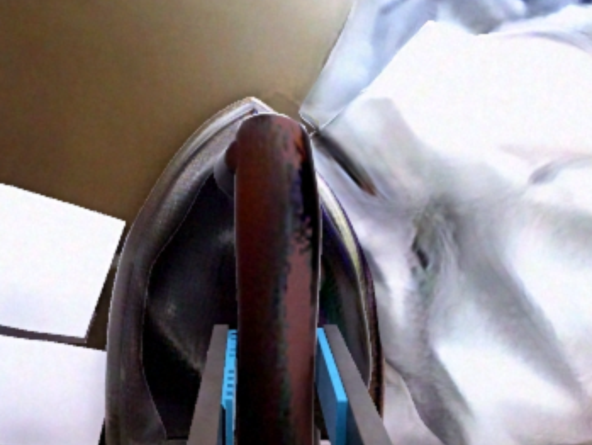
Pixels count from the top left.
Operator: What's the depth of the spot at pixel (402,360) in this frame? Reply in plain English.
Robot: 25.6 centimeters from the camera.
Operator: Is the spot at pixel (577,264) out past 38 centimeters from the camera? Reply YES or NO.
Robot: NO
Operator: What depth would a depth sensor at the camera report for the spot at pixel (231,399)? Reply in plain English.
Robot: 13.5 centimeters or so.
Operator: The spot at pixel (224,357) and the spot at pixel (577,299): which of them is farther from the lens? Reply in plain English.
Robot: The spot at pixel (577,299) is more distant.
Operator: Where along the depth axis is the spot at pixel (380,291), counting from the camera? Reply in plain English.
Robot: Approximately 25.9 centimeters.
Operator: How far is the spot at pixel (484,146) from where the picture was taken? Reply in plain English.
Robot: Around 22.3 centimeters.
